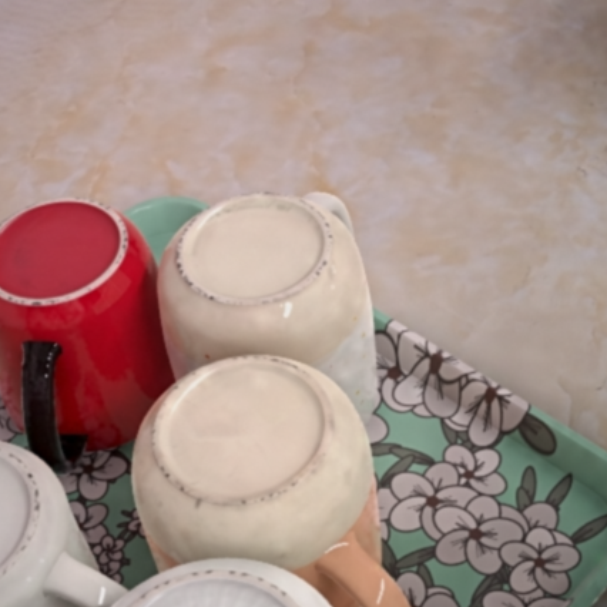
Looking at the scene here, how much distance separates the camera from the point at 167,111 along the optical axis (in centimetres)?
74.5

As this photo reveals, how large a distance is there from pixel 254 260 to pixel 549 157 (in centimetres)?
23.1

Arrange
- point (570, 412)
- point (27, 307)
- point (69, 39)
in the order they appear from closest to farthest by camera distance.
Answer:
point (27, 307) < point (570, 412) < point (69, 39)

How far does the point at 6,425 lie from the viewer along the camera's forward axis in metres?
0.601

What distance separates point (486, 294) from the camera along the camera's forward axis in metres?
0.628

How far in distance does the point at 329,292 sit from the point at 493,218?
178mm

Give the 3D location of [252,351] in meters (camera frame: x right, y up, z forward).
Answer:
(-0.020, -0.019, 0.507)

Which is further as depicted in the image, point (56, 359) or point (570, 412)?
point (570, 412)

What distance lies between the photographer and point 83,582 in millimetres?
458

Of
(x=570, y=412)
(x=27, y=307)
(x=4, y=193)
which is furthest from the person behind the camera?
(x=4, y=193)

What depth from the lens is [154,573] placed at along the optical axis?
540mm

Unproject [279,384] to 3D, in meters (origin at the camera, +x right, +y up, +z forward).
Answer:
(-0.009, -0.030, 0.479)

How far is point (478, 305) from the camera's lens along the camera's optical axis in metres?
0.623

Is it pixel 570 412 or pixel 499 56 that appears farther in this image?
pixel 499 56

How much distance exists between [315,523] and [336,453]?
2.6 cm

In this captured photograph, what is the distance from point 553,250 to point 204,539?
0.896 ft

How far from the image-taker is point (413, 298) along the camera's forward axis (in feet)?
2.069

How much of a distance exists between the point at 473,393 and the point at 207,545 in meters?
0.170

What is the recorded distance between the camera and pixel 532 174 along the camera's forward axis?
2.232ft

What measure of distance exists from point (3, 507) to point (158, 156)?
29.7 cm

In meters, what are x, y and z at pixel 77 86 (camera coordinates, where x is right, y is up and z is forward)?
(-0.133, 0.128, 0.770)

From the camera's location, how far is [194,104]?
0.747m
